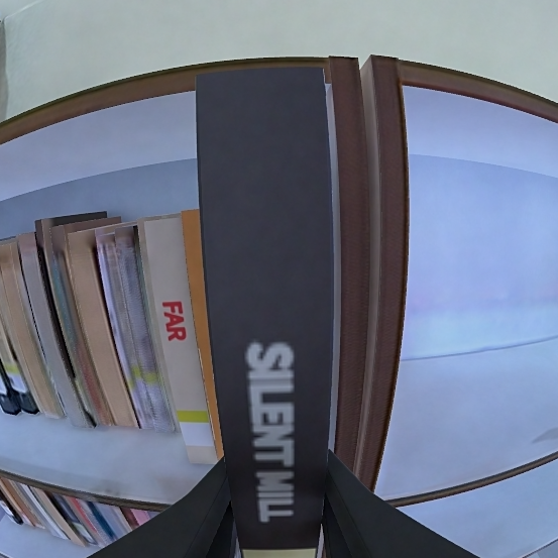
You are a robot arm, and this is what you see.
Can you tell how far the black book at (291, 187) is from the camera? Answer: 62 mm.
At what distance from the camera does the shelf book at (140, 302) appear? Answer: 254 mm.
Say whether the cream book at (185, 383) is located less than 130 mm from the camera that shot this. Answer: No.
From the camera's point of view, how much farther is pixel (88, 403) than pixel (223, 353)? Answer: 213 mm.
